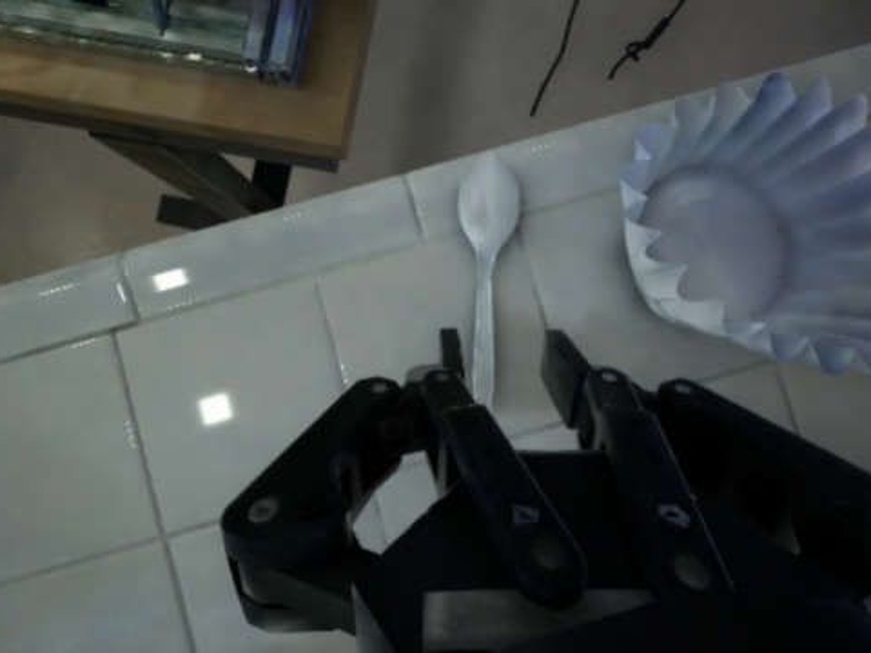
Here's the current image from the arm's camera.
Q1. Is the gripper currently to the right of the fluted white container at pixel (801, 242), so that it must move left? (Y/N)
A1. N.

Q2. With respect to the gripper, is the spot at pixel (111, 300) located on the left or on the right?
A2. Left.

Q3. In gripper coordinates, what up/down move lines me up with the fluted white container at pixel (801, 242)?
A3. Up by 3.1 cm.

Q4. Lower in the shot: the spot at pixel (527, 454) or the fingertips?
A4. The spot at pixel (527, 454).

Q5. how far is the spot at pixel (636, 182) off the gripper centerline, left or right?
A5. Right by 6.3 cm.

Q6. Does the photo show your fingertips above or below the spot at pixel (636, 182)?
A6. Below.

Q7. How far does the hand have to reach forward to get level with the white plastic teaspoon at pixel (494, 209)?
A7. 6.5 cm.

